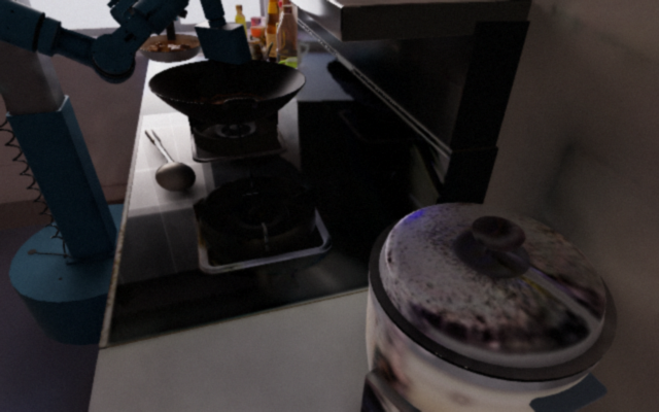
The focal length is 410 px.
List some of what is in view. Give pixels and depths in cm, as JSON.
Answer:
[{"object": "burner pan support", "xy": [231, 191], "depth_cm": 91.3}, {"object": "long metal ladle", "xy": [169, 179], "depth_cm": 94.2}]

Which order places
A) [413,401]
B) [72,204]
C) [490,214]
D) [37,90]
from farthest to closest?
1. [72,204]
2. [37,90]
3. [490,214]
4. [413,401]

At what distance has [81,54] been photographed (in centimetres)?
84.9

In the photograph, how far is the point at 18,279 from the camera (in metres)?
1.415

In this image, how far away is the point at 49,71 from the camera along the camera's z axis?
3.944 ft

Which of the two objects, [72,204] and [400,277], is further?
[72,204]

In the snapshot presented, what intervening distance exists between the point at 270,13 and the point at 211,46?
30.72 inches

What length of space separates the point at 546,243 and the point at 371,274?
197 millimetres

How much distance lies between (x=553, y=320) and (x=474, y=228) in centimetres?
10.9

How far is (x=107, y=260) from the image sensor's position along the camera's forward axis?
1.501m

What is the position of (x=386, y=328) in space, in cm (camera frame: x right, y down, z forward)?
(5.8, 12.5, 42.1)

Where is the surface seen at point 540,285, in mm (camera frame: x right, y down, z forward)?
(204, 77, 399)

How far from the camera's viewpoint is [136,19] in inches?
32.65

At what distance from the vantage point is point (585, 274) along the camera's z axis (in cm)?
42.1

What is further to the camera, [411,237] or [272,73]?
[272,73]

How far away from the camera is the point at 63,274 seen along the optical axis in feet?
4.719

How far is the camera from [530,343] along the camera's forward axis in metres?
0.355

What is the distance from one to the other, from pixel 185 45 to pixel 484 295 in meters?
1.133
